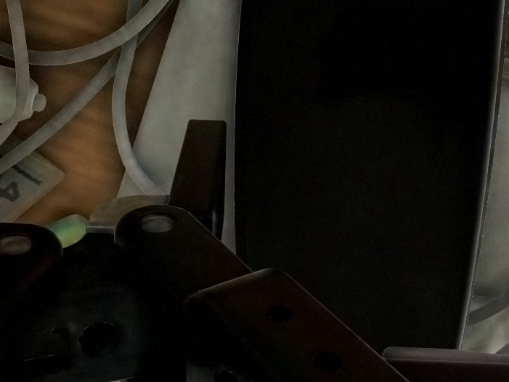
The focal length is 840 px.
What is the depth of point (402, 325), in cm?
20.6
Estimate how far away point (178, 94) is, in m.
0.226
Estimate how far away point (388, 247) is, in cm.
20.0
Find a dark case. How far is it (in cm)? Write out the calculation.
Location: (325, 102)
Endpoints: (237, 51), (502, 75)
Apparent span = sqrt((502 - 237)^2 + (75 - 51)^2) = 266 px
Actual span ≈ 6.2 cm
Distance from the camera = focal length * actual span / apparent span = 840 * 6.2 / 266 = 19.6 cm
